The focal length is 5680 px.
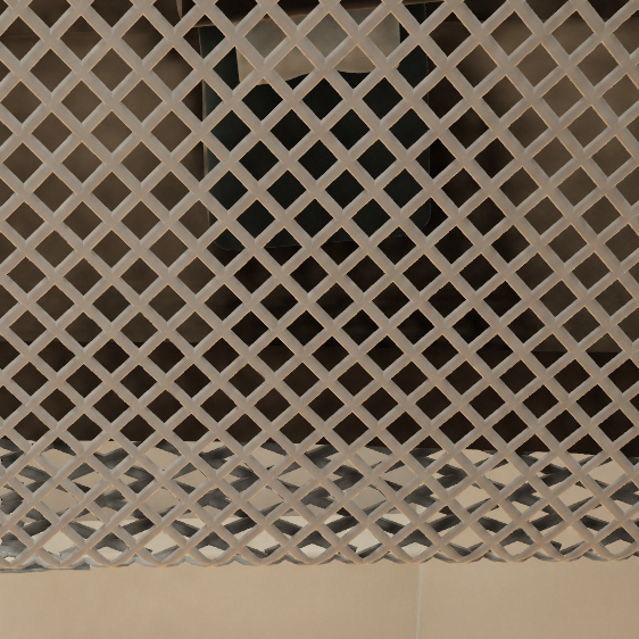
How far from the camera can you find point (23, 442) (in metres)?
0.57

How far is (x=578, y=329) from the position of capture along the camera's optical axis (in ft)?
1.86

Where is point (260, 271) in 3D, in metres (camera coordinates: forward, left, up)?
(0.564, 0.006, 0.005)

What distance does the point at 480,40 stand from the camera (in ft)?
1.61

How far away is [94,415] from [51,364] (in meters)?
0.04

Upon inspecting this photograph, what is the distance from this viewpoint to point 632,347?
21.63 inches

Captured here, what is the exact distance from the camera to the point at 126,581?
152.8 centimetres

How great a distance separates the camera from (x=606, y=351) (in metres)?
0.57

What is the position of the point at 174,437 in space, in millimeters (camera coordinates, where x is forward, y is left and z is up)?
(566, 14, -12)

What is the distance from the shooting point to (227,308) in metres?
0.57

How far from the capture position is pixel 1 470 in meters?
0.57

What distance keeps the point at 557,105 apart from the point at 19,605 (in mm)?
982

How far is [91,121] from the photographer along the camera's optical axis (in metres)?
0.50

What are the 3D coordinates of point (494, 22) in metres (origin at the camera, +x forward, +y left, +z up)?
(0.487, -0.015, 0.026)
